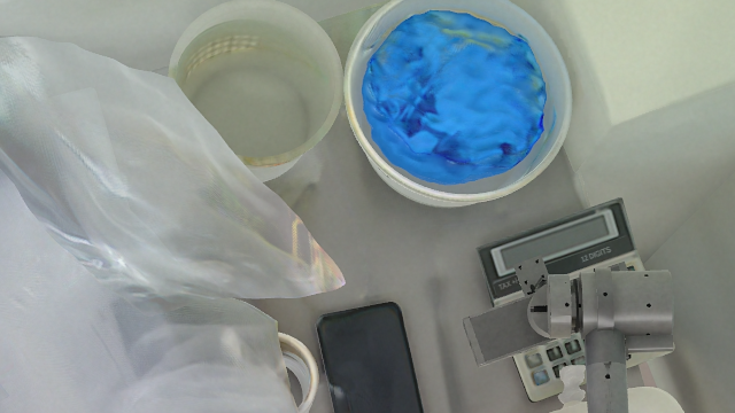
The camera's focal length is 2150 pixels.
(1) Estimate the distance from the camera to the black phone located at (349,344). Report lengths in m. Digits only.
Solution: 2.00
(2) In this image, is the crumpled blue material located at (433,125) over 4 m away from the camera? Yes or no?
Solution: No.
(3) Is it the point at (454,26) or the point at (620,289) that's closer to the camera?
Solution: point at (620,289)
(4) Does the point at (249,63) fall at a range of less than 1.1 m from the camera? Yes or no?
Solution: No.
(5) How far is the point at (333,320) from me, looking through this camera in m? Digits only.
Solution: 2.00
